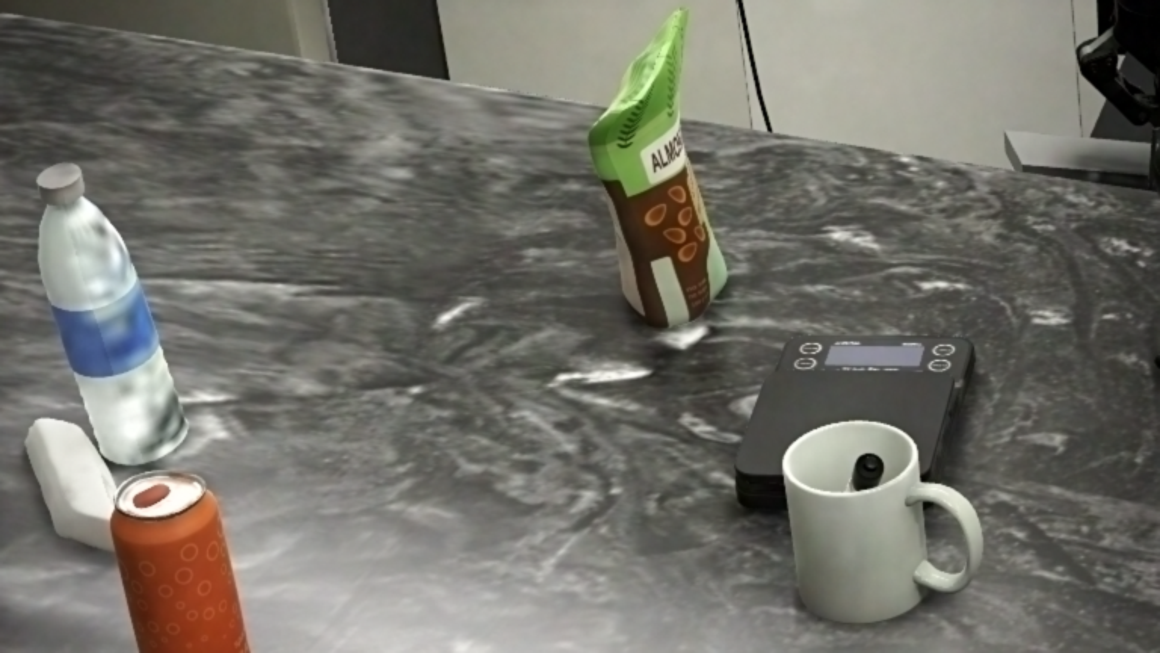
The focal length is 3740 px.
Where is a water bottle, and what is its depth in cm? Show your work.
Pixel: (139, 416)
Edge pixels: (63, 345), (150, 315)
Span in pixels = sqrt((150 - 63)**2 + (345 - 315)**2) = 92 px
Physical span ~ 6.1 cm
Depth = focal length * physical span / span in pixels = 3740 * 6.1 / 92 = 248.0 cm
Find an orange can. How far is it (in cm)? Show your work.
Pixel: (169, 534)
Edge pixels: (122, 579), (229, 555)
Span in pixels = sqrt((229 - 122)**2 + (579 - 555)**2) = 110 px
Physical span ~ 6.4 cm
Depth = focal length * physical span / span in pixels = 3740 * 6.4 / 110 = 217.6 cm
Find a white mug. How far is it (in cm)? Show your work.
Pixel: (846, 582)
Edge pixels: (871, 421), (898, 616)
Span in pixels = sqrt((898 - 871)**2 + (616 - 421)**2) = 197 px
Physical span ~ 11.9 cm
Depth = focal length * physical span / span in pixels = 3740 * 11.9 / 197 = 225.9 cm
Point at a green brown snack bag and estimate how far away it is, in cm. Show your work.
Pixel: (659, 236)
Edge pixels: (635, 59), (675, 326)
Span in pixels = sqrt((675 - 635)**2 + (326 - 59)**2) = 270 px
Physical span ~ 19.3 cm
Depth = focal length * physical span / span in pixels = 3740 * 19.3 / 270 = 267.3 cm
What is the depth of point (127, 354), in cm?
248.8
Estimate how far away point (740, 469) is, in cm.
237.1
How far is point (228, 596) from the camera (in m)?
2.22
